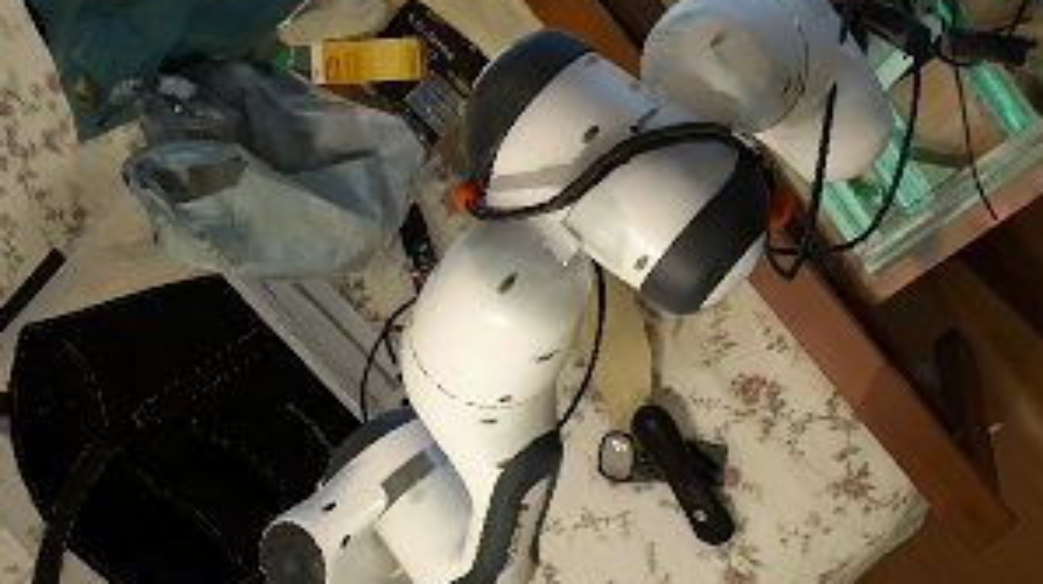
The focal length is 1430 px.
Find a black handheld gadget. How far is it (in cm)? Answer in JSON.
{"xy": [659, 424], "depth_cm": 161.9}
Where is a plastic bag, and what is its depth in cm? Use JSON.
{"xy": [271, 169], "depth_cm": 157.9}
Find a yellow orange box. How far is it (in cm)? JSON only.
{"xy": [379, 68], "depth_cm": 165.5}
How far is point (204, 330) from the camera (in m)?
1.60
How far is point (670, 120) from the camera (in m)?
0.91
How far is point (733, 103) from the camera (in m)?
0.94
